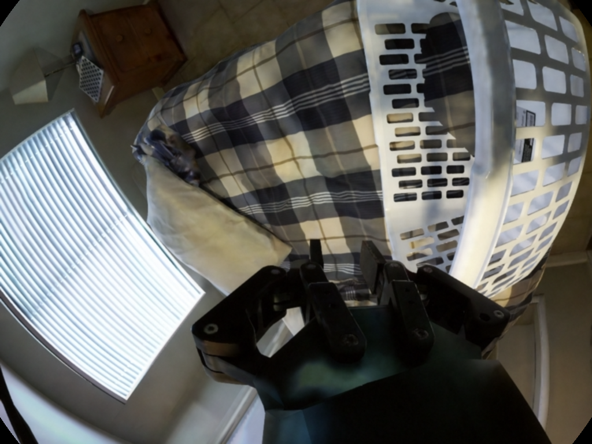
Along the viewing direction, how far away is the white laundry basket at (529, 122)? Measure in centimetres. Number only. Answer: 25.2
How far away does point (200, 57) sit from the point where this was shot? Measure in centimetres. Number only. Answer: 129.7
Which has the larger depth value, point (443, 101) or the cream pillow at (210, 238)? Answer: cream pillow at (210, 238)
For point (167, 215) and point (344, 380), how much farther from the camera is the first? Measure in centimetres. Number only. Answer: 88.9
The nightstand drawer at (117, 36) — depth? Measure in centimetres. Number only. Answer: 86.4
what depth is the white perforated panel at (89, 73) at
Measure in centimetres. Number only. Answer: 86.4
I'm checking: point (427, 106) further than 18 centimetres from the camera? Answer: yep
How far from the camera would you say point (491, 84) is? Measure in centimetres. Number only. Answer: 9.9
